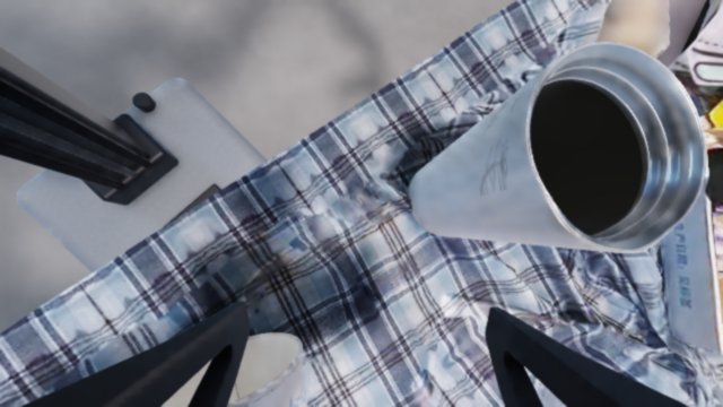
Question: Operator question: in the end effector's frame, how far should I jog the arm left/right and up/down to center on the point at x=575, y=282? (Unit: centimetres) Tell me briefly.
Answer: The gripper should go 20.1 centimetres right and 9.7 centimetres down.

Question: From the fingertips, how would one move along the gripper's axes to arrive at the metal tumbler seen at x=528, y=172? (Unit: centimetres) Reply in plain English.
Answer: 6.1 centimetres right, 4.9 centimetres up and 2.5 centimetres forward in the hand's frame.

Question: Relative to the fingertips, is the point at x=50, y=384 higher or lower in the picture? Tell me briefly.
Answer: The point at x=50, y=384 is lower in the picture.

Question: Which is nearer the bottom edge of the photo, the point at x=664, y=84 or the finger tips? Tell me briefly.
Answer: The finger tips are closer to the bottom edge than the point at x=664, y=84.

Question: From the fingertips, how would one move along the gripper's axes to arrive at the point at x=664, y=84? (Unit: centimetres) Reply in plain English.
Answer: 12.9 centimetres right, 8.0 centimetres up and 5.5 centimetres forward in the hand's frame.

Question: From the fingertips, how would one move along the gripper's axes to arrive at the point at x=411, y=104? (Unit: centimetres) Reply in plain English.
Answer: 4.2 centimetres right, 6.1 centimetres up and 21.6 centimetres forward in the hand's frame.

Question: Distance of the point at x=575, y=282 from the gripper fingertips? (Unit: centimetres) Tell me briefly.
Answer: Distance is 27.4 centimetres.

